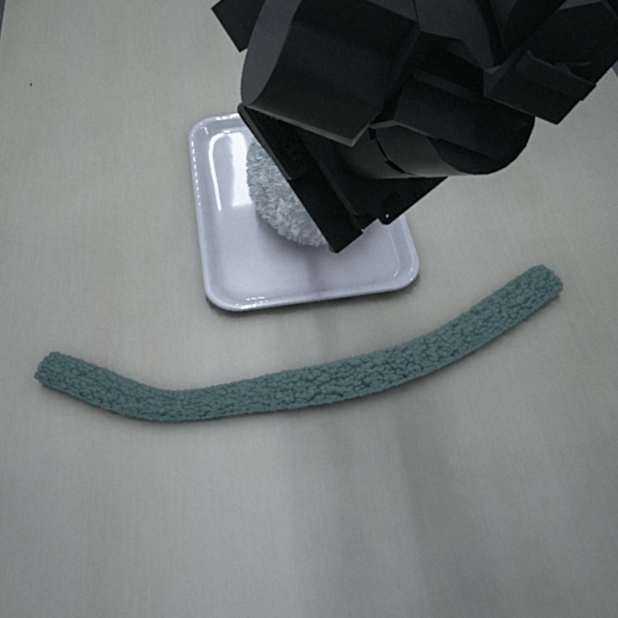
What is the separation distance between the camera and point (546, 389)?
68.7 centimetres

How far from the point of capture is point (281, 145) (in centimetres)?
45.1

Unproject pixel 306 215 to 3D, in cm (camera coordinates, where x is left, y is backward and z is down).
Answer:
(0.2, -72.6, -8.2)

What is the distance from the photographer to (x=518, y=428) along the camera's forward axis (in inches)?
26.20

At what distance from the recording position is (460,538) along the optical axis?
0.611m

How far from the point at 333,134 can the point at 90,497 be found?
398 millimetres

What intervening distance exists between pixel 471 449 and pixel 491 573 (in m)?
0.098

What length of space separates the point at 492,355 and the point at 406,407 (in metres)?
0.092

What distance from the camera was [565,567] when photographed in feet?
1.959

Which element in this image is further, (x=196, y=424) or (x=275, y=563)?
(x=196, y=424)

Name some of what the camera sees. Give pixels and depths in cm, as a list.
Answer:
- teal scarf (441, 346): 69.3 cm

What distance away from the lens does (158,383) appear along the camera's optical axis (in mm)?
695

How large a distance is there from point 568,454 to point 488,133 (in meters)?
0.376

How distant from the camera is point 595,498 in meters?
0.629

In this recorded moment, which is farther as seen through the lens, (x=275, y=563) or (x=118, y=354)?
(x=118, y=354)

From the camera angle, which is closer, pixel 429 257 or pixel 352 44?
pixel 352 44

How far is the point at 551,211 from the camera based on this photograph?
0.810 meters

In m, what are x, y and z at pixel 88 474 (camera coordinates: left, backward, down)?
(0.172, -0.645, 0.129)
